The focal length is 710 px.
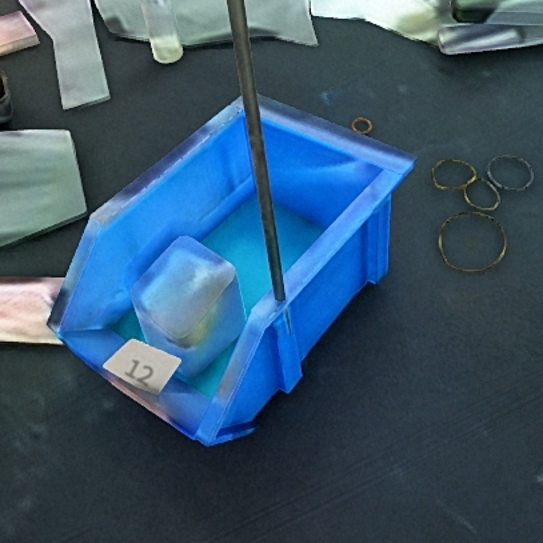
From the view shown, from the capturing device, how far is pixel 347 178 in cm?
43.1

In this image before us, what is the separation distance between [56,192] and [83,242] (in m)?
0.14

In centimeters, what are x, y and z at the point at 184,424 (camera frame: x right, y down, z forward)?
(-4.4, 7.7, 36.1)

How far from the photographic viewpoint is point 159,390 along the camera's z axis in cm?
38.3

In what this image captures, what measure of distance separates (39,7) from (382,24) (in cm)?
35.6

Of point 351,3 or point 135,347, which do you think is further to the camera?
point 351,3

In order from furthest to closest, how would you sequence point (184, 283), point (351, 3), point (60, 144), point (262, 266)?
1. point (351, 3)
2. point (60, 144)
3. point (262, 266)
4. point (184, 283)

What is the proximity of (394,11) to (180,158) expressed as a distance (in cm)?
34.2

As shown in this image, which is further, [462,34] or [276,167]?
[462,34]

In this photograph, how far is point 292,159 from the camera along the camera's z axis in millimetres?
454

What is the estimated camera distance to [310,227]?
482mm

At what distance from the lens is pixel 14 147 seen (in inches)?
21.93

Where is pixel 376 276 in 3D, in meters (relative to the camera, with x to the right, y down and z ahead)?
(0.065, 0.003, 0.440)

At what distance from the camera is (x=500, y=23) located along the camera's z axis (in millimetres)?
589

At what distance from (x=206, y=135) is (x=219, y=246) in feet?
0.25

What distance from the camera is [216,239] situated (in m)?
0.48

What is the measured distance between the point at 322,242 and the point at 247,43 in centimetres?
14.8

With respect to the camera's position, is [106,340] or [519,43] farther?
[519,43]

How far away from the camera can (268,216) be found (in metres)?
0.30

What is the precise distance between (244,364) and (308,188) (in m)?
0.16

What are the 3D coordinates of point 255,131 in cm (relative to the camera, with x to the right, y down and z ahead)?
(-0.6, -5.3, 26.7)

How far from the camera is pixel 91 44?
0.68m

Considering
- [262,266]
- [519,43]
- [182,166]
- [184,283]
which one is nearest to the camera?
[184,283]
